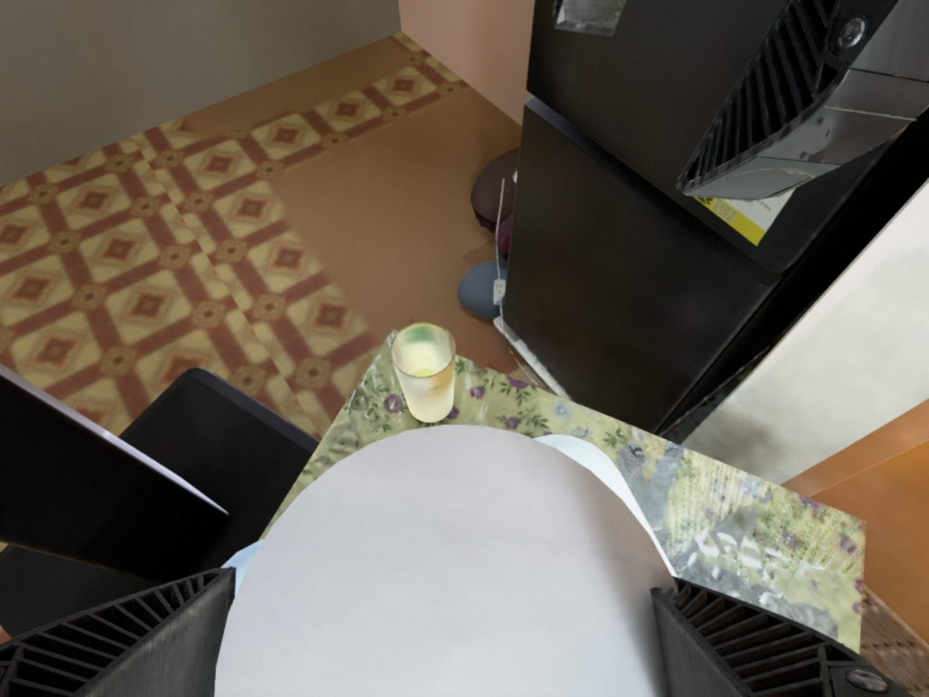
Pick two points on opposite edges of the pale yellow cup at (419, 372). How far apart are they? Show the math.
Real size ≈ 6.2 cm
Edges: (396, 372), (454, 372)
Size in the image = 454 - 396 = 58 px
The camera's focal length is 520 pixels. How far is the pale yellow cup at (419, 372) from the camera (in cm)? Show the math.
Distance from the camera = focal length × real size / size in the image = 520 × 6.2 / 58 = 55.6 cm
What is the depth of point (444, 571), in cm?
11.0
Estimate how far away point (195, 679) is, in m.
0.103
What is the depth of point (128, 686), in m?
0.083
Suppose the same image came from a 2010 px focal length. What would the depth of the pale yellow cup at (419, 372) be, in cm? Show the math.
Distance from the camera = focal length × real size / size in the image = 2010 × 6.2 / 58 = 214.9 cm
